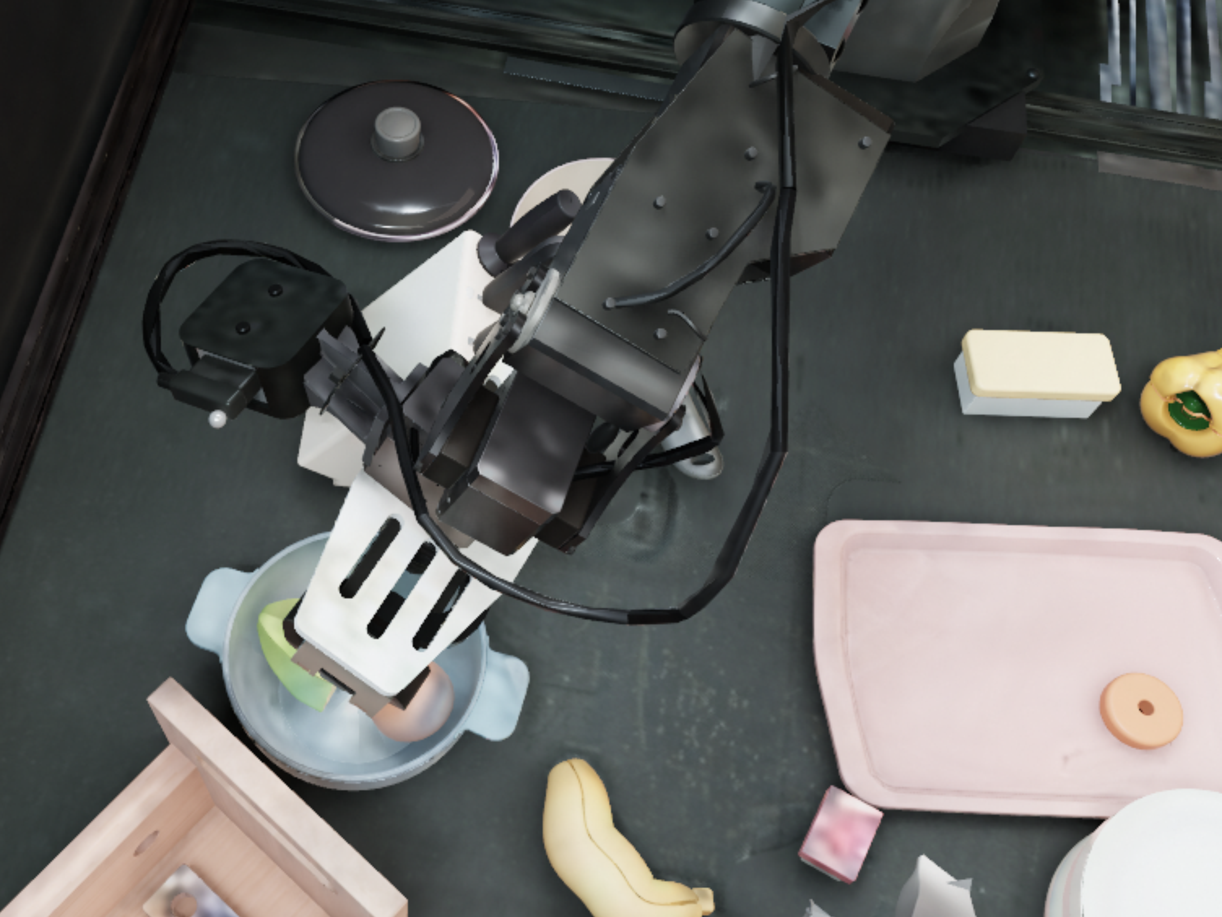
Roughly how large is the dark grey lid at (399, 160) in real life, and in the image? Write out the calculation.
True size ≈ 12.1 cm
Edges: (294, 160), (498, 160)
Apparent size = 498 - 294 = 204 px
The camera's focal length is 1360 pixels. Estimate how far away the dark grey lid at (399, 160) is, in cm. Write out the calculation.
Depth = focal length * true size / apparent size = 1360 * 12.1 / 204 = 80.7 cm
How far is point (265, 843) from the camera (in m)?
0.574
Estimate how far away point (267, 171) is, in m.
0.808
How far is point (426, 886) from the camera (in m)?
0.615
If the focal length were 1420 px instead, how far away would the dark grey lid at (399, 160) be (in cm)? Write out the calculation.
Depth = focal length * true size / apparent size = 1420 * 12.1 / 204 = 84.2 cm
